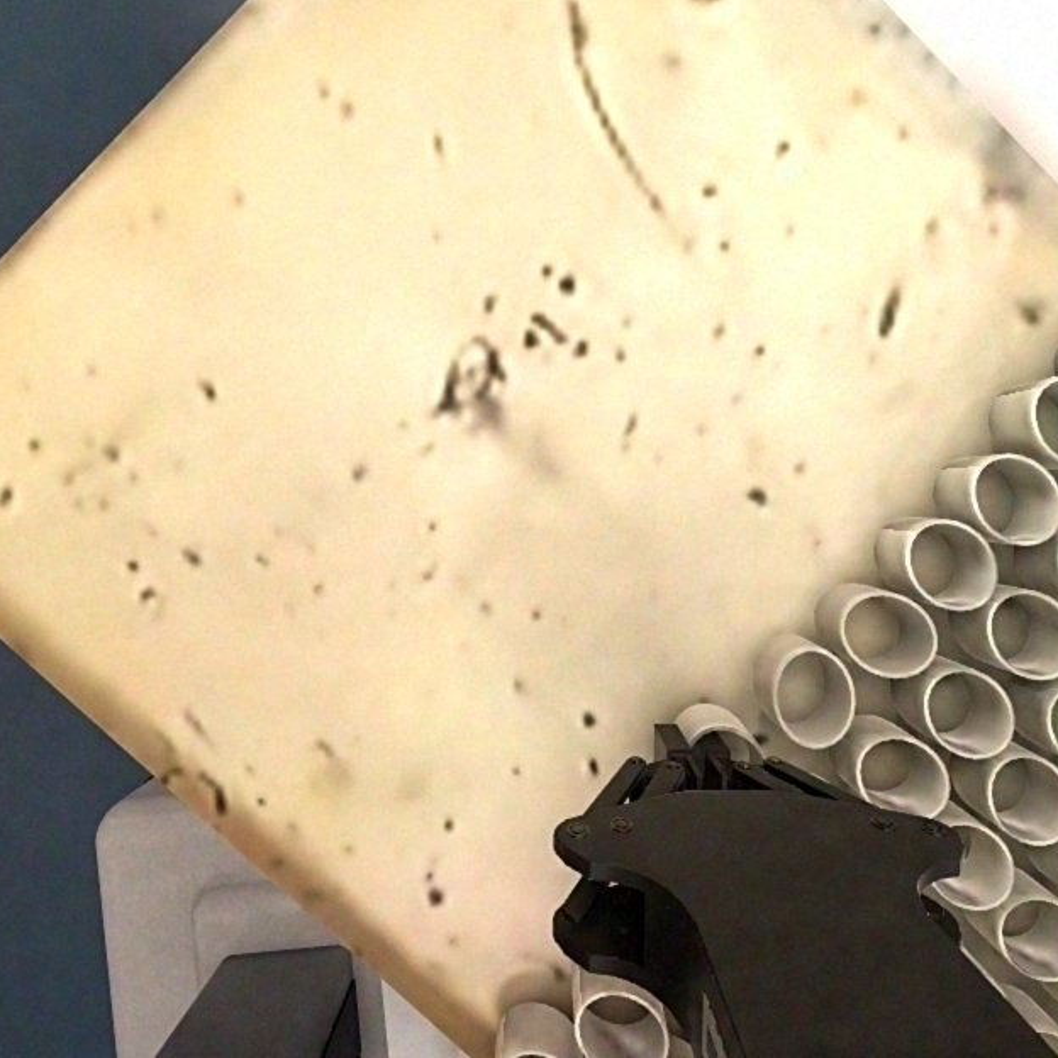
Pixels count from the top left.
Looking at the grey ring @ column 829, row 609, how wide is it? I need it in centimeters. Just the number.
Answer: 2.6
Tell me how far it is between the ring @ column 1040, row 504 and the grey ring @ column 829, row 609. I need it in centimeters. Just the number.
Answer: 8.1
